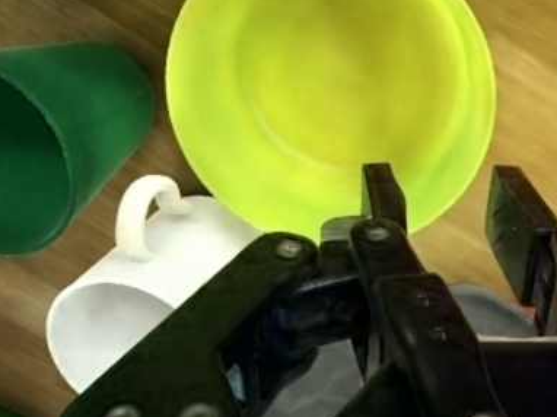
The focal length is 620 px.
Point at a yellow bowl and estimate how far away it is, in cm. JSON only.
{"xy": [328, 10], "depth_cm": 25.6}
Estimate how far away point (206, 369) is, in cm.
9.1
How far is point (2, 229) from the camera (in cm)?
24.6
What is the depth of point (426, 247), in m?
0.294
